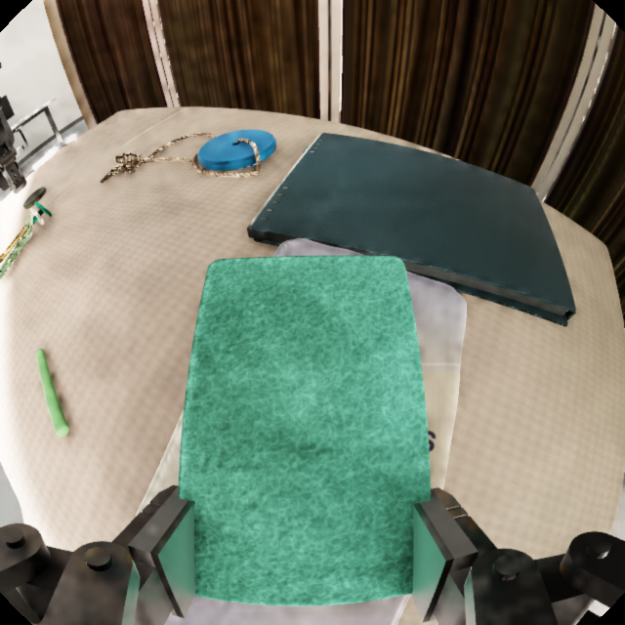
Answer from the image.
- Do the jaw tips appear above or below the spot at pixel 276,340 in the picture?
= below
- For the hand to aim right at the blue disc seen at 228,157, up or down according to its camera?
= up
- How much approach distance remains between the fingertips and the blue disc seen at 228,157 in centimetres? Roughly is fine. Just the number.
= 23
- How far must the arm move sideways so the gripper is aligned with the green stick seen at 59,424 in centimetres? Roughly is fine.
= left 18
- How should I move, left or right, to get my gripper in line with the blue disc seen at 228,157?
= left
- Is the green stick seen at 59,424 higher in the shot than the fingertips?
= yes
